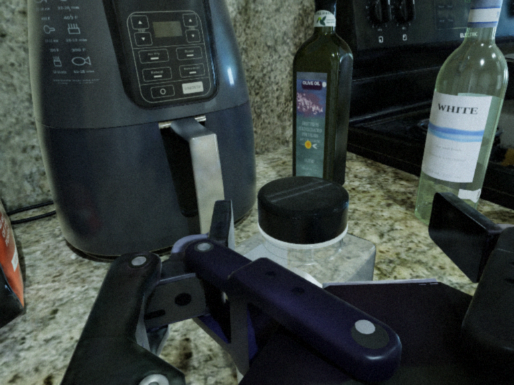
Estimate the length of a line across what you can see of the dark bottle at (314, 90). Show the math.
Physical span ≈ 9.1 cm
Edge pixels: (292, 89), (350, 93)
Span in pixels = √((350 - 292)² + (93 - 89)²) = 58 px
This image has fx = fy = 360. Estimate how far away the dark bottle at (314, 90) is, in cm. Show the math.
Depth = focal length · physical span / span in pixels = 360 · 9.1 / 58 = 56.5 cm
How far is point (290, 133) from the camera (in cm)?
82.2
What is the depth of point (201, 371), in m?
0.302
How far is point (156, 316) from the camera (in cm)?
10.7
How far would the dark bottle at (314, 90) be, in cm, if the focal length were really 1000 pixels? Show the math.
Depth = focal length · physical span / span in pixels = 1000 · 9.1 / 58 = 156.9 cm
